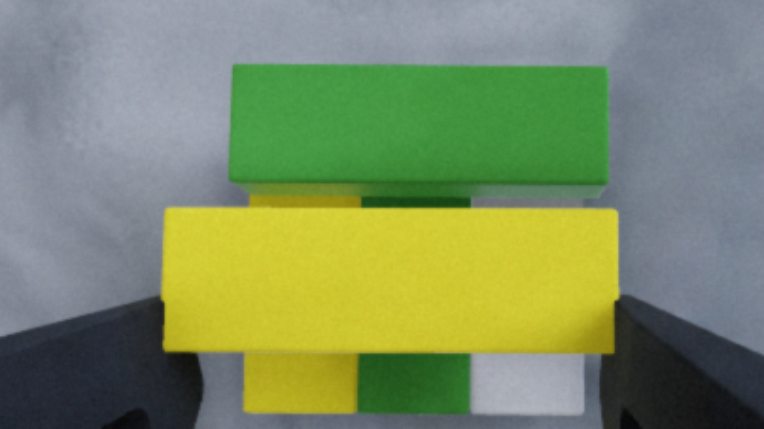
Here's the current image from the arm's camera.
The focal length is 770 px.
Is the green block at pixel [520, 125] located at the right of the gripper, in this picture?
yes
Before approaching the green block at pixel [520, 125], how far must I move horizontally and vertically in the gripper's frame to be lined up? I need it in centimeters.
Go 2 centimeters to the right and 2 centimeters up.
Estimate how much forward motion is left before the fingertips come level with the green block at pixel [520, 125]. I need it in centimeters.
Roughly 2 centimeters ahead of the tips.
